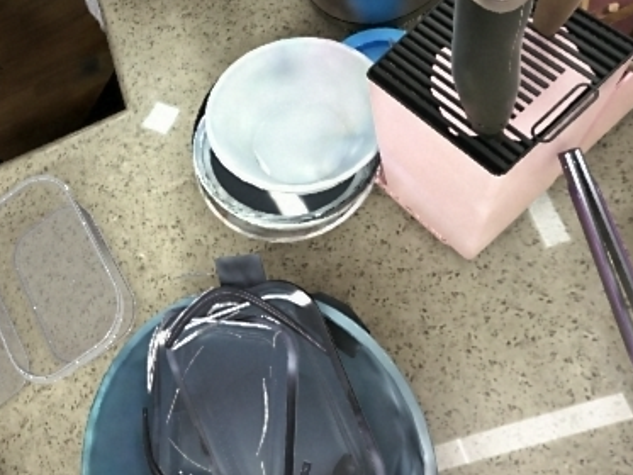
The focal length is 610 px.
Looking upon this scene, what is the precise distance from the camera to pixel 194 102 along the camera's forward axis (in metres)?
0.63

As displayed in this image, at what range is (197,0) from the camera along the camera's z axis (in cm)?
65.5

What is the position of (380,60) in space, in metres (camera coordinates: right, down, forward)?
(0.034, -0.102, 0.353)

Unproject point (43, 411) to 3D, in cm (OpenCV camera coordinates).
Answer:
(-27.6, 17.4, 58.3)

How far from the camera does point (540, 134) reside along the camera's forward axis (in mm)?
330

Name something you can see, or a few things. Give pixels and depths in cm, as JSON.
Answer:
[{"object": "dark grey handled knife", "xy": [494, 46], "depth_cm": 23.6}, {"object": "clear plastic container", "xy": [82, 299], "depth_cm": 59.8}]

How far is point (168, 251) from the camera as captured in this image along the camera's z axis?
1.958 feet

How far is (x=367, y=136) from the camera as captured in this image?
1.693 feet

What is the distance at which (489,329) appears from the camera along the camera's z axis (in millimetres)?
537

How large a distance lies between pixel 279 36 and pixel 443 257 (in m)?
0.28

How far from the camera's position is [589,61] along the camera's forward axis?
0.33 meters

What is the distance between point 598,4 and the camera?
19.53 inches
